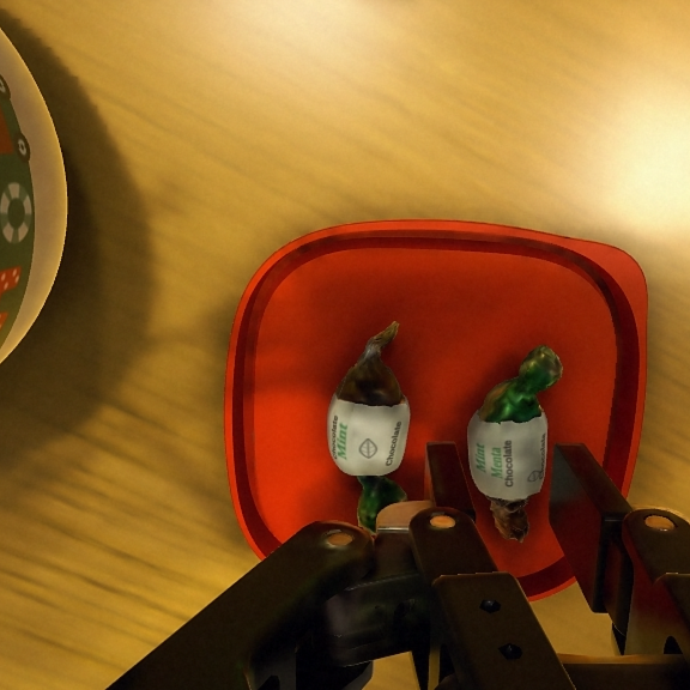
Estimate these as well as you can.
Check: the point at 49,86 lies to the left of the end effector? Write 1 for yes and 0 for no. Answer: 1
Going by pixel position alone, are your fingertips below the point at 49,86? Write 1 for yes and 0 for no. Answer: 1.
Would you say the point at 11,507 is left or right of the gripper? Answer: Left for the point at 11,507.
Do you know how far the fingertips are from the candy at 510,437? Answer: 1.2cm from the fingertips.
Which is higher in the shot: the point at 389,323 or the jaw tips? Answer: In the shot, the point at 389,323 appears higher than the jaw tips.
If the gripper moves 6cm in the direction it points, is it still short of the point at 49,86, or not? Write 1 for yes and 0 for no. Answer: 0
